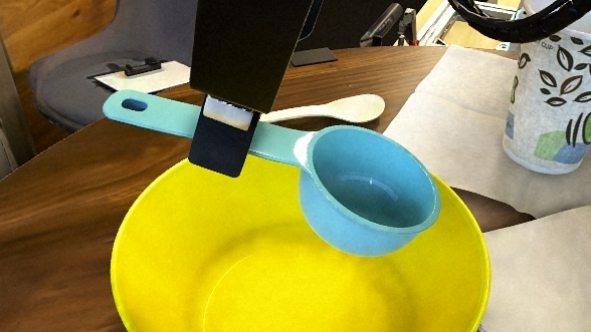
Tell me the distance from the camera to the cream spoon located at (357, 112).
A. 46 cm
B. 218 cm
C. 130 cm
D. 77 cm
A
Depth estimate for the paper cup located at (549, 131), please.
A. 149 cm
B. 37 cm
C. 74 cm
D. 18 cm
B
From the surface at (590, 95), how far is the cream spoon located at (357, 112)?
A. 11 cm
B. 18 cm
B
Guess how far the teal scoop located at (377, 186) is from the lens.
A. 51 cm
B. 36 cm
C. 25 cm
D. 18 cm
C
